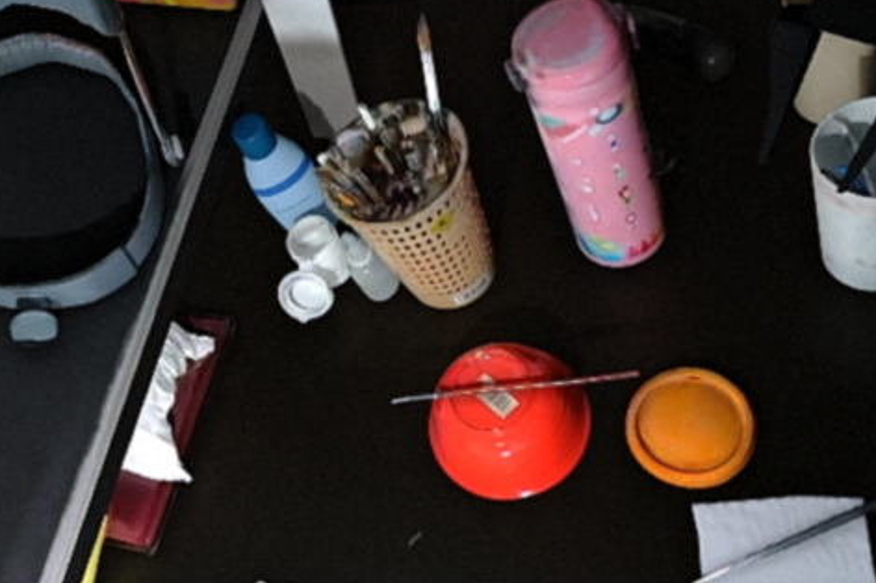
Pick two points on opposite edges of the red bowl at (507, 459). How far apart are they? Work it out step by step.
Real size: about 10.5 cm
Opposite edges: (434, 452), (587, 437)
Size in the image = sqrt((587 - 434)^2 + (452 - 437)^2) = 154 px
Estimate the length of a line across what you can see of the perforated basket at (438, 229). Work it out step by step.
Real size: about 10.3 cm
Opposite edges: (324, 201), (469, 150)
Size in the image = sqrt((469 - 324)^2 + (201 - 150)^2) = 154 px
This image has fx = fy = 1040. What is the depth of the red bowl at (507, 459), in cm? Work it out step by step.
Depth = focal length * real size / size in the image = 1040 * 10.5 / 154 = 70.9 cm
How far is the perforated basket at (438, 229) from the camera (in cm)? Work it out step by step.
Depth = focal length * real size / size in the image = 1040 * 10.3 / 154 = 69.6 cm
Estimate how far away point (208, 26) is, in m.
0.798
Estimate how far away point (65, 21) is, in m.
0.832
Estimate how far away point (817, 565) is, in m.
0.613
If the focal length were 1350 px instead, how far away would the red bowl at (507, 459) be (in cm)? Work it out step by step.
Depth = focal length * real size / size in the image = 1350 * 10.5 / 154 = 92.0 cm
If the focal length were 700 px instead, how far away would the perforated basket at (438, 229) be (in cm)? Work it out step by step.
Depth = focal length * real size / size in the image = 700 * 10.3 / 154 = 46.8 cm
